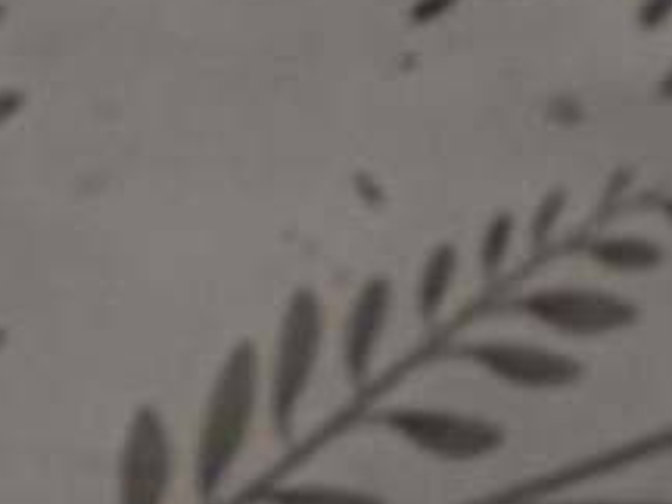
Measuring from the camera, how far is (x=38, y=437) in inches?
6.32

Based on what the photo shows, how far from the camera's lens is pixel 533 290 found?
158 mm

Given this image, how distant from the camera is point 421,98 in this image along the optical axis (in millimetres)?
163

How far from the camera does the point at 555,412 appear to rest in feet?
0.51

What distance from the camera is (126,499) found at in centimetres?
15.9

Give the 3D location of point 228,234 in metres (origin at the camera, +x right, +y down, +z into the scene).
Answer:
(-0.008, -0.001, 0.162)

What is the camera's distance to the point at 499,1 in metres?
0.16

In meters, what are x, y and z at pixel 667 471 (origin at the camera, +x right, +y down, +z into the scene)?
(0.024, 0.016, 0.154)

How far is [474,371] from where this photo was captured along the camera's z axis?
15.7cm

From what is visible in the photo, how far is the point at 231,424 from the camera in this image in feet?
0.52

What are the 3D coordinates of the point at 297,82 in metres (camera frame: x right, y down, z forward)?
(-0.003, -0.013, 0.164)

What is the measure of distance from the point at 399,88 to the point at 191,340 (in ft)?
0.08

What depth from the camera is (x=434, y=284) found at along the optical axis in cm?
15.9
